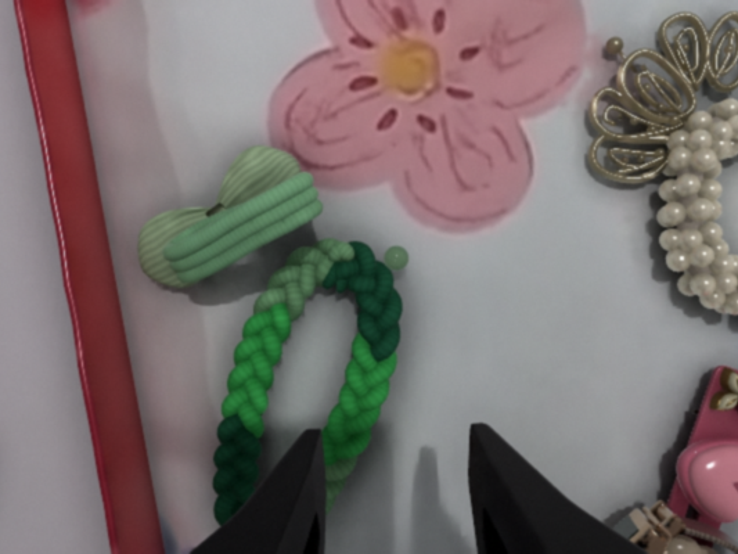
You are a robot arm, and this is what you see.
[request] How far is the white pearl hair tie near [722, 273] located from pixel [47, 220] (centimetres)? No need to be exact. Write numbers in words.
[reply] Eighteen centimetres
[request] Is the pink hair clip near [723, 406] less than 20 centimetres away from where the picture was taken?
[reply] Yes
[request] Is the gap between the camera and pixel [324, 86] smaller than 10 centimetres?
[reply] No
